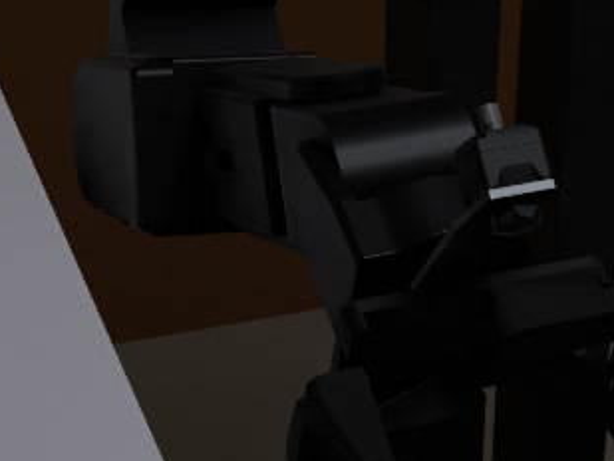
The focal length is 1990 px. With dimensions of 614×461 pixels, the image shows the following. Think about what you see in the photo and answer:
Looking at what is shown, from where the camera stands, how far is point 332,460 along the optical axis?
70.4 cm

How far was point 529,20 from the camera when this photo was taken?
1.279 m

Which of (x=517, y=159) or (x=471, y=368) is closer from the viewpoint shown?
(x=517, y=159)

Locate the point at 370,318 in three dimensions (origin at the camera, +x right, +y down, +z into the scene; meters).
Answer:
(0.023, 0.031, 0.707)

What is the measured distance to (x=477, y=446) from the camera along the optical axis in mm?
1350

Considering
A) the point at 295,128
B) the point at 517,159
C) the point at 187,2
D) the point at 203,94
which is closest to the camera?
the point at 517,159

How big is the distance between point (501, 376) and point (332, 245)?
0.085 meters

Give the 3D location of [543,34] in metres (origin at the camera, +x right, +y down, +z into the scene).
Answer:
(0.150, -0.124, 1.262)

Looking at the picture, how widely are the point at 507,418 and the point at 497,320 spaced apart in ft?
2.382

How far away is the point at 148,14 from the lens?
1.063 m

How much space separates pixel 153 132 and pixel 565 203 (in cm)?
40.5

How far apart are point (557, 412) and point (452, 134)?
24.49 inches

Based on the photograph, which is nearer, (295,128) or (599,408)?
(295,128)

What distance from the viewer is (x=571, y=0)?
47.78 inches

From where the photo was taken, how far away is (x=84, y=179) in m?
1.082

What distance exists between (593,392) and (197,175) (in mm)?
490

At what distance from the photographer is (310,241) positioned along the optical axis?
778 millimetres

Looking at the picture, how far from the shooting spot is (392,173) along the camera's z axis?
760 mm

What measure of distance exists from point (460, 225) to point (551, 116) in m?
0.596

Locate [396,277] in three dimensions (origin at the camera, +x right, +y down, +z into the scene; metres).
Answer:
(0.033, 0.017, 0.733)

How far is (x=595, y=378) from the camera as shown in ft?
4.448

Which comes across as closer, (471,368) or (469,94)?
(471,368)

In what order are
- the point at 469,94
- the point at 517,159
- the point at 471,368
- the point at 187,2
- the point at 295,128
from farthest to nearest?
the point at 469,94
the point at 187,2
the point at 295,128
the point at 471,368
the point at 517,159
